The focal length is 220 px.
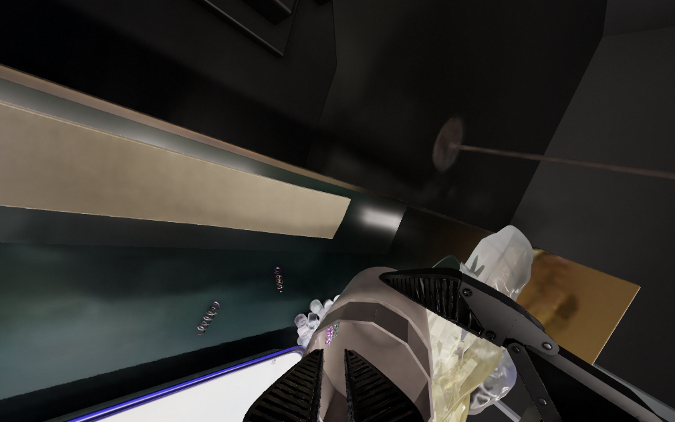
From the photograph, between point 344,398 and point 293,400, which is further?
point 344,398

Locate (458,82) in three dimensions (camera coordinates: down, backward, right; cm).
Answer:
(-89.9, -157.3, 84.3)

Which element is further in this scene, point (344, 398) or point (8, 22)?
point (8, 22)

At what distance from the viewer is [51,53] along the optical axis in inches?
13.73

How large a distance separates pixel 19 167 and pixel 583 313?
1.378 meters

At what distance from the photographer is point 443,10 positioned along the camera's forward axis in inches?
49.02

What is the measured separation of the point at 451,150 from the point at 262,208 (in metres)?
1.884

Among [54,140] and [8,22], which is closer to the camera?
[54,140]

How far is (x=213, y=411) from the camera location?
0.204 m

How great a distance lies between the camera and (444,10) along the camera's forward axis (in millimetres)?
1251

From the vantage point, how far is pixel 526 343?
0.120 metres

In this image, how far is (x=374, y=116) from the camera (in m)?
1.200

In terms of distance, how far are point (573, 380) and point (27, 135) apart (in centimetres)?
27.4

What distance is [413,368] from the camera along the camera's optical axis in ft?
0.536

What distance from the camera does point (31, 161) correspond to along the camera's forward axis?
9.1 cm

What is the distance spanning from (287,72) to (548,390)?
68.6 cm

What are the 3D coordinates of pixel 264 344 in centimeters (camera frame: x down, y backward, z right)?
(13.0, -21.8, -7.2)

